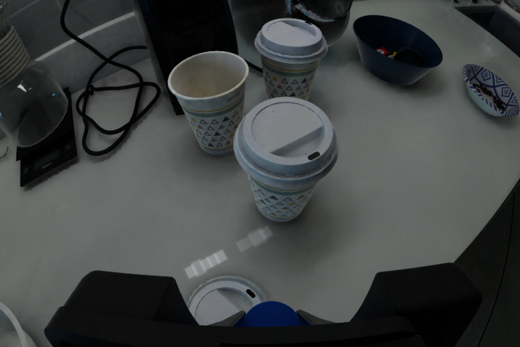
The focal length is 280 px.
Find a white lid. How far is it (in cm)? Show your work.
Position in the image: (279, 152)
Endpoints: (233, 142), (338, 142)
Span in pixels = 338 - 233 = 105 px
Actual span ~ 8.9 cm
Depth = focal length * actual span / span in pixels = 280 * 8.9 / 105 = 23.7 cm
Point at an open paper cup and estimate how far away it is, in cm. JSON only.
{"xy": [208, 109], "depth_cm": 28.6}
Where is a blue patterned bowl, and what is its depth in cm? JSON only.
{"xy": [476, 71], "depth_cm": 44.2}
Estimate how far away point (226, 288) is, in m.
0.269
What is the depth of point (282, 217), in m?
0.305
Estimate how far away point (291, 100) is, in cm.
24.5
